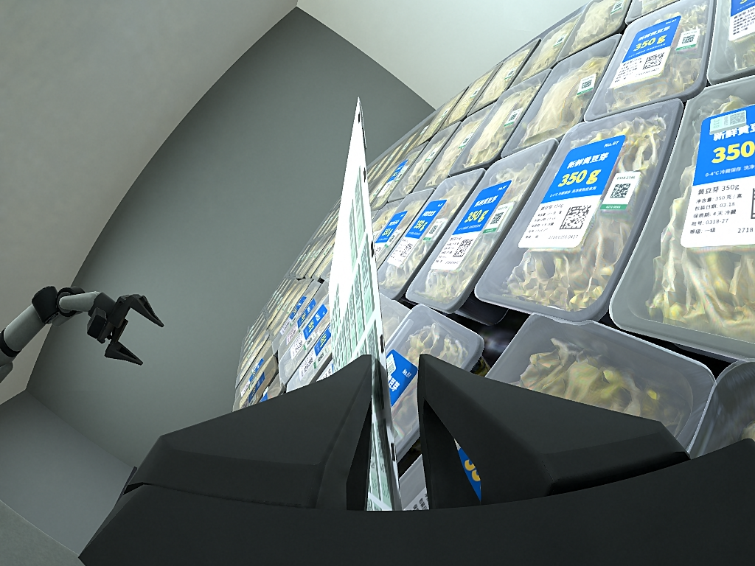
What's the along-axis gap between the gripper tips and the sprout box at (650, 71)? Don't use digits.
Sixteen centimetres.

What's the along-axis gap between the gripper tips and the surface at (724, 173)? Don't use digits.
Four centimetres.

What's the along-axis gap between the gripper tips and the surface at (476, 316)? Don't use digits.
Eighteen centimetres.

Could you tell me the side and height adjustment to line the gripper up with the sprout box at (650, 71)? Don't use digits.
Right by twenty-one centimetres, up by fifteen centimetres.

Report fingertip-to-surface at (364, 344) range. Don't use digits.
Two centimetres.

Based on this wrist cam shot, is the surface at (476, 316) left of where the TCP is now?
No.

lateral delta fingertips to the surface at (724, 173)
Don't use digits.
Right by sixteen centimetres.

